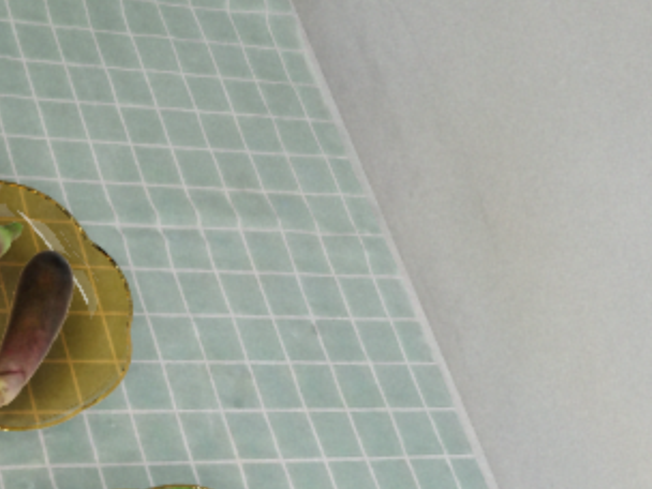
As far as I can tell, the point at (558,438) is 1.36 m from the camera.
The point at (67,54) is at a depth of 1.51 m.
Measured from the camera, the dark purple eggplant at (9,374) is 1.19 m away.
As far as I can tell, the point at (348,86) is 1.65 m from the camera.
